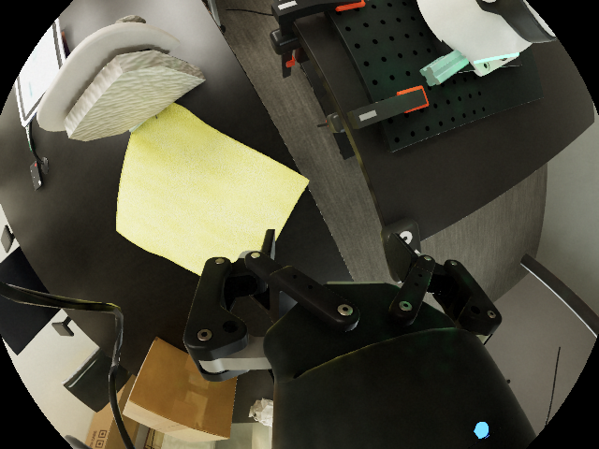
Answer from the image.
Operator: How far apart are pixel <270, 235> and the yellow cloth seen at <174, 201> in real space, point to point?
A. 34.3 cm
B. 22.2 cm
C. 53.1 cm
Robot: A
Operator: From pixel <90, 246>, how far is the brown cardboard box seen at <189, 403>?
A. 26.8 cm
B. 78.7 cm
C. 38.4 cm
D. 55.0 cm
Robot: D
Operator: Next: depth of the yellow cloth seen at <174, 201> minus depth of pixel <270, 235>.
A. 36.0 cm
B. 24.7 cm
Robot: B
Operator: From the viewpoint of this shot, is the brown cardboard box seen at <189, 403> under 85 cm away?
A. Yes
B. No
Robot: A
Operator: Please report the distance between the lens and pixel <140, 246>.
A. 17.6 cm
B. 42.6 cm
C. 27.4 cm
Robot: B
